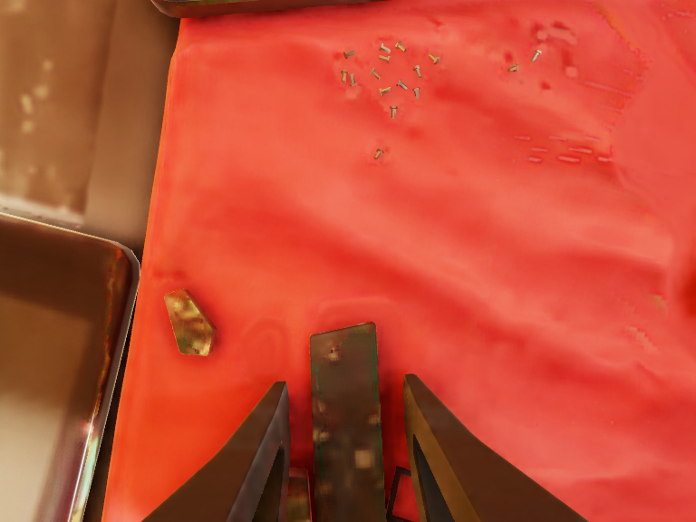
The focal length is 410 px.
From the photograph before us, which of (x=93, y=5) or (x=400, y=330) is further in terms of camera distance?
(x=93, y=5)

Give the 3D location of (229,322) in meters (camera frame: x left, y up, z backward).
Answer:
(0.032, -0.017, -0.111)

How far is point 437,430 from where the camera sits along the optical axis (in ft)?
0.252

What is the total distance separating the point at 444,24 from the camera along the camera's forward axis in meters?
0.117

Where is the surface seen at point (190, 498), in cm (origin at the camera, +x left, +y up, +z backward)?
(2.4, -3.6, -6.1)

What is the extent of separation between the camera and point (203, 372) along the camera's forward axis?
110mm

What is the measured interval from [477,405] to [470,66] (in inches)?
3.73

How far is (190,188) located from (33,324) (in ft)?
0.218

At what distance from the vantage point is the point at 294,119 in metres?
0.113

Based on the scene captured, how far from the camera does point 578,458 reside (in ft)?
0.371

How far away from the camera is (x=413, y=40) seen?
11.5 cm

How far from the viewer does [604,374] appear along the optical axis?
11.7cm

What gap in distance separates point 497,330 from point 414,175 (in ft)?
0.162

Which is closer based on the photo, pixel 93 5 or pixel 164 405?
pixel 164 405

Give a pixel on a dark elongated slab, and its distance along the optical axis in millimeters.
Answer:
(333, 427), 106 millimeters

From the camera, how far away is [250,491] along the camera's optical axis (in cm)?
6.8

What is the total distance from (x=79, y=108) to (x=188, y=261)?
70 mm
